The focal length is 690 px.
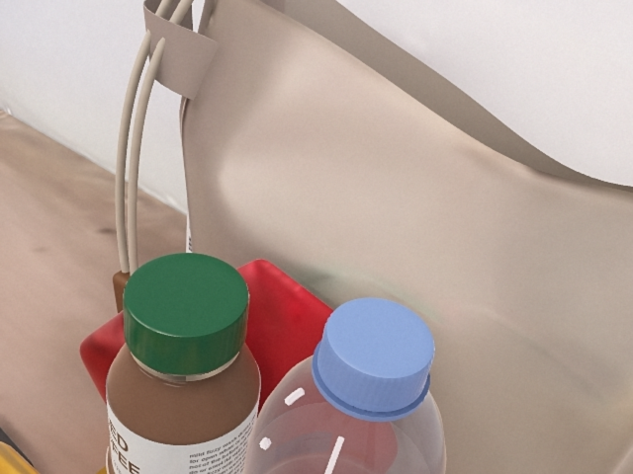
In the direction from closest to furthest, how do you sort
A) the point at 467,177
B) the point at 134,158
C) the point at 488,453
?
the point at 467,177 → the point at 488,453 → the point at 134,158

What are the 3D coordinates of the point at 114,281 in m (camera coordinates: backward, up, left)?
(-0.374, -0.024, 0.110)

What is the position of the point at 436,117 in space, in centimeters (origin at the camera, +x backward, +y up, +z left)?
(-26.9, 4.7, -4.7)

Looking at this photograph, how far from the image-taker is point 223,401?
9.44 inches

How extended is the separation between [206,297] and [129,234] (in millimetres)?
144

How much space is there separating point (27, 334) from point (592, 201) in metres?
0.34

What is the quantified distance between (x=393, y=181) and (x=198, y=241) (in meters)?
0.12

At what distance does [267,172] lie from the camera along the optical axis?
0.941ft

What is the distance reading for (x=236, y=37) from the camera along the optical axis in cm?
28.7

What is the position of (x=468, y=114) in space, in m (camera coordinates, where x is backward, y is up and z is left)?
(-0.296, 0.053, -0.065)

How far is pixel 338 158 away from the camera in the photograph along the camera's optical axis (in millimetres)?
279

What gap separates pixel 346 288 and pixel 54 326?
0.755 feet

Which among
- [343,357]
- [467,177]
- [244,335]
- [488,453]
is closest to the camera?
[343,357]

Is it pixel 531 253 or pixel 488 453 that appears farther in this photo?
pixel 488 453

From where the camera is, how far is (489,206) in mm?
267

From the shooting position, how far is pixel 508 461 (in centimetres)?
29.7

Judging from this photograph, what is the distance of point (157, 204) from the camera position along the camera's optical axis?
21.64 inches

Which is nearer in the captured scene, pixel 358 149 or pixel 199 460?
pixel 199 460

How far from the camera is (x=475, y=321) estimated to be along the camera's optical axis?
0.27 metres

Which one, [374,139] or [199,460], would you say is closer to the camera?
[199,460]

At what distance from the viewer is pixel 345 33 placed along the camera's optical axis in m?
0.31

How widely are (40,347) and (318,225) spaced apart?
0.23 m

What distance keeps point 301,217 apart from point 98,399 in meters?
0.19
